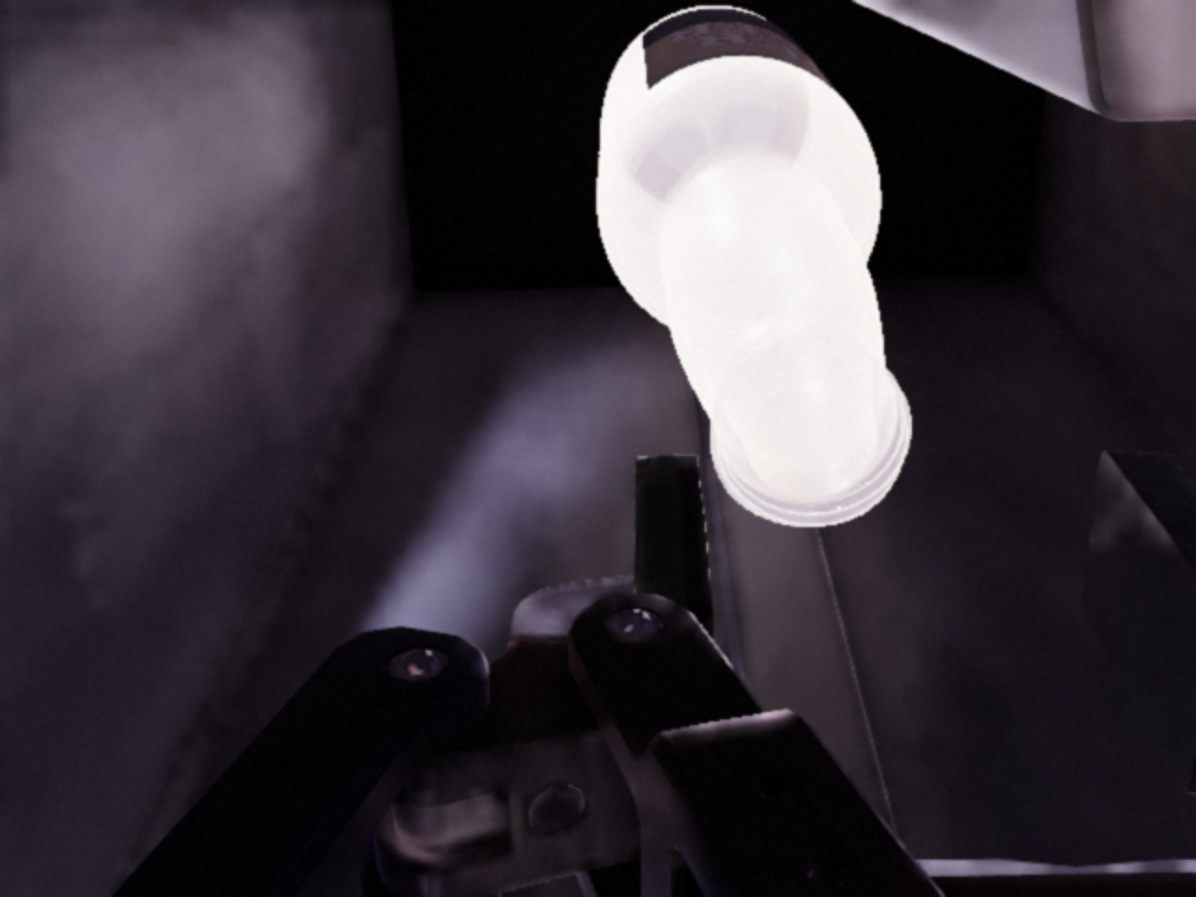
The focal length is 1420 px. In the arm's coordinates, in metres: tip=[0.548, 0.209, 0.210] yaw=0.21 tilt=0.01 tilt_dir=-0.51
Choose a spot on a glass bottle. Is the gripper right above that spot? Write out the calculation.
Glass bottle: at (752, 255)
Where the gripper would land: (733, 120)
Offset right in the image ≈ -0.012 m
Offset up in the image ≈ 0.017 m (measured parallel to the ground, though from here the point appears below the landing spot)
Image right, in the arm's axes = (cos(yaw), sin(yaw)) = (cos(0.21), sin(0.21)) = (0.978, 0.208)
Image up, in the arm's axes = (-sin(yaw), cos(yaw)) = (-0.208, 0.978)
Move = offset right × image right + offset up × image up = -0.012 × (0.978, 0.208) + 0.017 × (-0.208, 0.978) = (-0.015, 0.014) m
New position = tip + move = (0.548, 0.209) + (-0.015, 0.014) = (0.533, 0.223) m
Length of the move = √((-0.015)² + 0.014²) = 0.021 m
Lined up (within 0.02 m)? 0.021 ≥ 0.02, so no
